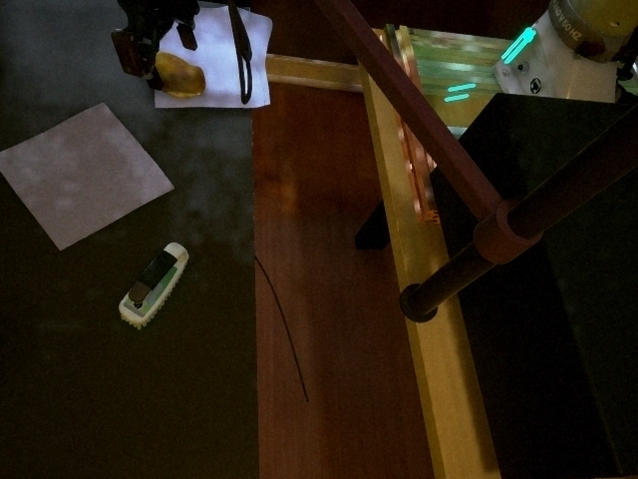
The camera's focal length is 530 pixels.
<question>Depth of the white scrub brush at <165, 277> from the viewer? Round it.</question>
<answer>25 inches</answer>
<question>What's the distance between the surface at <85, 157> and the flat napkin at <70, 184>? Round it.</question>
<answer>2 inches</answer>
<question>Quick check: how far is the surface at <523, 406> from the white scrub brush at <165, 277>? Round it.</question>
<answer>17 inches</answer>
<question>how far is it the surface at <232, 41> to the surface at <91, 67>
Round it.</question>
<answer>9 inches</answer>
<question>What is the distance between the surface at <105, 181> and the surface at <284, 303>, measured point to point? Round it.</question>
<answer>33 inches</answer>
